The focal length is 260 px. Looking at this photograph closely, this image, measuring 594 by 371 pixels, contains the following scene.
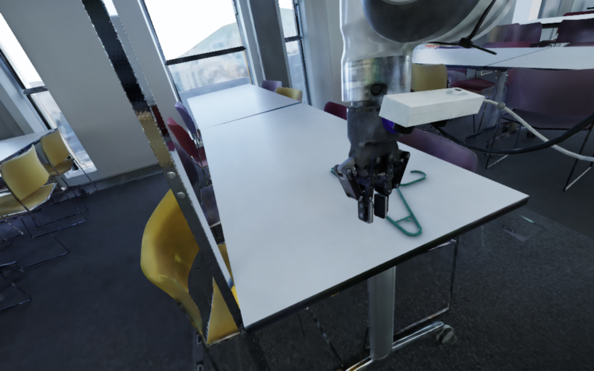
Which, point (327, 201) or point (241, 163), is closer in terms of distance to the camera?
point (327, 201)

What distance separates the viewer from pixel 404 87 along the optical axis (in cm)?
31.6

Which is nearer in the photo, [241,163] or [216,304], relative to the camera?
[216,304]

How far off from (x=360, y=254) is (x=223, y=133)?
4.083 ft

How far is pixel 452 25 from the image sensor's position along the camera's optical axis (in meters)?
0.20

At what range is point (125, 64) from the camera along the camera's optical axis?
1.134ft

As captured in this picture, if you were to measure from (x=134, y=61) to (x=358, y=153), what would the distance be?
329mm

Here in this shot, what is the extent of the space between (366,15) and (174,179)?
360 mm

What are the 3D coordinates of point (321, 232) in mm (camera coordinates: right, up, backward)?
(63, -120, -674)

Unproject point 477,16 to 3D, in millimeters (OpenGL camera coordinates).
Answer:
(149, 140, -218)

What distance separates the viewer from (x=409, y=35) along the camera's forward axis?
0.21 m

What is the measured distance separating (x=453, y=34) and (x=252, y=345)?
0.76 m

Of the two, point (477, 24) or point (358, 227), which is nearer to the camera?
point (477, 24)

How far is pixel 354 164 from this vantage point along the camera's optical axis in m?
0.36

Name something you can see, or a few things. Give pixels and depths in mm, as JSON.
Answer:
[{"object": "clothes rack", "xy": [108, 22], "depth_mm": 322}, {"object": "green hanger", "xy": [415, 221], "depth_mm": 638}]

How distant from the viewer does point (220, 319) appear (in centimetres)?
88.2

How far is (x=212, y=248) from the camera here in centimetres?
51.2

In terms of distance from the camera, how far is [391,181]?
40.5cm
